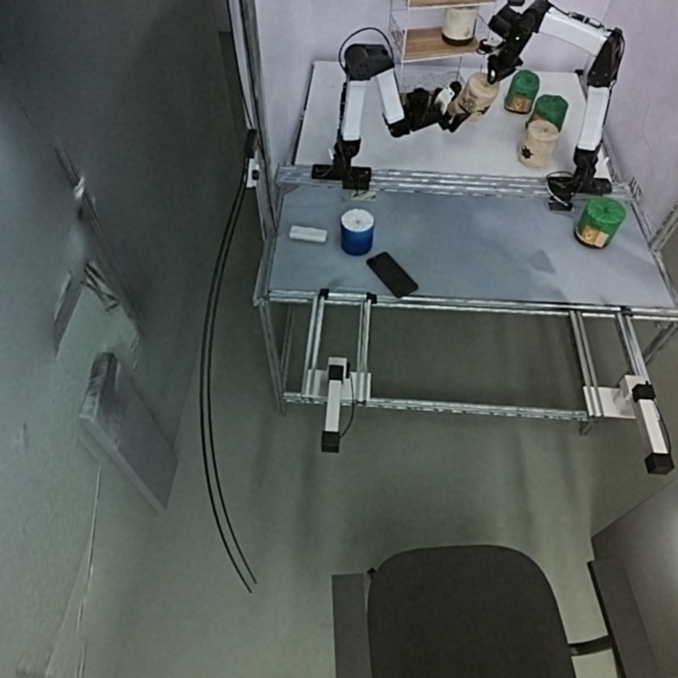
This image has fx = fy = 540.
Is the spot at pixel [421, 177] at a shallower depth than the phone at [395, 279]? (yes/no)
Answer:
no
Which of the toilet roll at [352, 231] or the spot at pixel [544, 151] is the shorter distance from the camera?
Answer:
the toilet roll at [352, 231]
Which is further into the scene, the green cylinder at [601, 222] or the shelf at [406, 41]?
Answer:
the shelf
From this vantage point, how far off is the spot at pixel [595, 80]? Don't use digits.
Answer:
one hundred fifty-two centimetres
